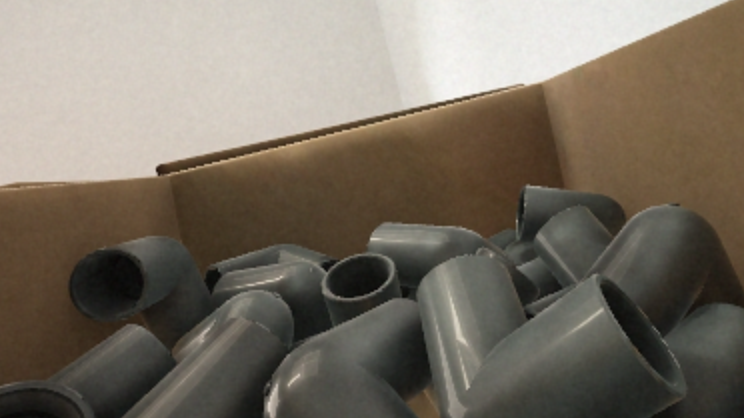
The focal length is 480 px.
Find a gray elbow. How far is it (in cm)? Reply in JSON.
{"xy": [603, 393], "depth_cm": 8.1}
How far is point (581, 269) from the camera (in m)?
0.160
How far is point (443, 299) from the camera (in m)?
0.112
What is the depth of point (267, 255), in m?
0.228
